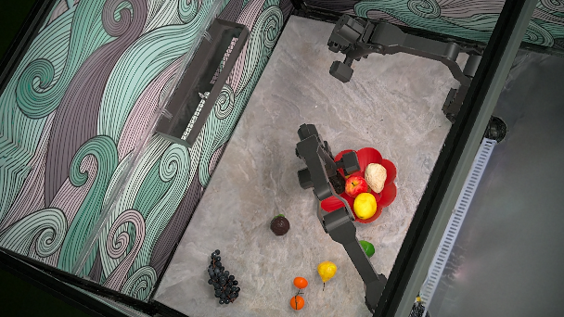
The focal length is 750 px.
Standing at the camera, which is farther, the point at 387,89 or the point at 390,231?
the point at 387,89

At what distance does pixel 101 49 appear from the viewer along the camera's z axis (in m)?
1.960

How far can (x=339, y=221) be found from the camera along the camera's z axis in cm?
190.8

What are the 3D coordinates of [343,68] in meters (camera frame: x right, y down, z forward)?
(0.172, -0.253, 2.083)

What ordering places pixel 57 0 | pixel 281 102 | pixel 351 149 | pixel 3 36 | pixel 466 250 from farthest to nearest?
1. pixel 3 36
2. pixel 281 102
3. pixel 351 149
4. pixel 466 250
5. pixel 57 0

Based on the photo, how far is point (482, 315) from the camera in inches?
79.87

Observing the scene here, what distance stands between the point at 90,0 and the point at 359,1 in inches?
39.31

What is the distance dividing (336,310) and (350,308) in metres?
0.043

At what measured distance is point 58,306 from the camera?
3461 mm

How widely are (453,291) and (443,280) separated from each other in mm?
41

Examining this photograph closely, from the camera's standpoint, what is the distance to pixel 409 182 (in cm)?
225.8

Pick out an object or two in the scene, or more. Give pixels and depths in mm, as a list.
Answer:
- small yellow fruit [326, 274]: 2190 mm
- pale pear [373, 171]: 2233 mm
- large yellow lemon [368, 203]: 2208 mm
- red apple [354, 185]: 2244 mm
- dark purple round fruit [276, 227]: 2295 mm

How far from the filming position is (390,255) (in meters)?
2.190

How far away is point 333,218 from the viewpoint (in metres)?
1.914

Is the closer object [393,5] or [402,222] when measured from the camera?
[402,222]

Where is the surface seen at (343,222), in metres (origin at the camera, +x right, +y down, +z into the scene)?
(0.158, 0.165, 1.908)

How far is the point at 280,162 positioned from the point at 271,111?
0.650 ft

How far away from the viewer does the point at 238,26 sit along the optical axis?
2.261m
